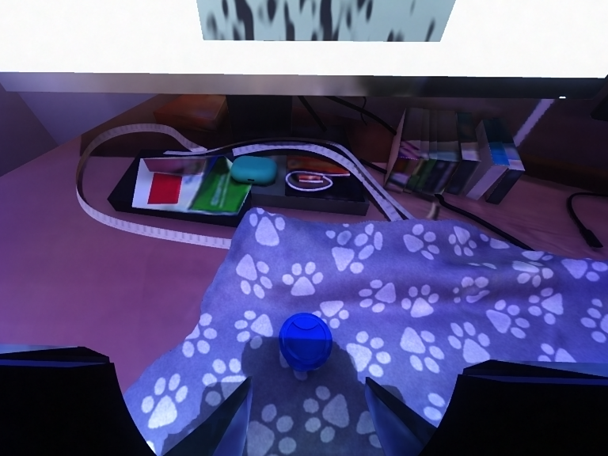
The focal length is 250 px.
Input: Of the two, the leaflet at (170, 187) and the small blue container at (306, 351), which one is farther back?
Output: leaflet
Input: Give me the depth of pixel (188, 222). Use inches.
Output: 12
Input: Say which is more distant from the camera: pixel (559, 172) or pixel (453, 21).
Output: pixel (559, 172)
